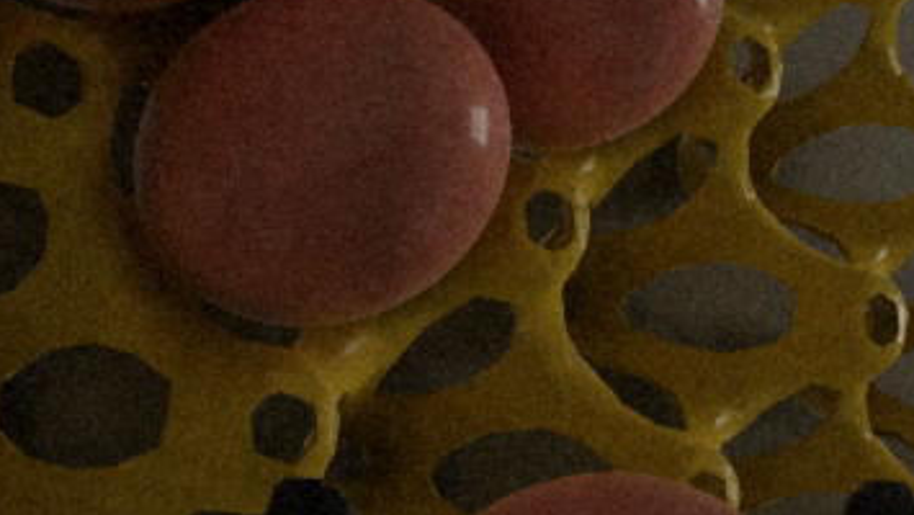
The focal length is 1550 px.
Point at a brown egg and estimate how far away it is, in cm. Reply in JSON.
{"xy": [328, 99], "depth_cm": 17.2}
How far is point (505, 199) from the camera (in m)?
0.208
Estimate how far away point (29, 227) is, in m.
0.219
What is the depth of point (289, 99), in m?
0.173
